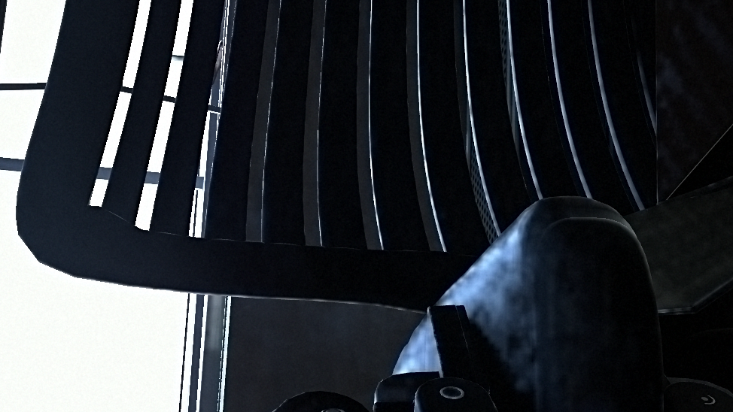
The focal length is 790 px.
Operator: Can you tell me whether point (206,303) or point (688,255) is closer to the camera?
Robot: point (688,255)
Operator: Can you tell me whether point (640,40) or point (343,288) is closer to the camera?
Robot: point (343,288)
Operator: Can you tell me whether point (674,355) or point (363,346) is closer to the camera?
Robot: point (674,355)
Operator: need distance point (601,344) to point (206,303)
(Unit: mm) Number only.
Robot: 950
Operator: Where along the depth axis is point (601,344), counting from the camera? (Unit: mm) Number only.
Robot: 122
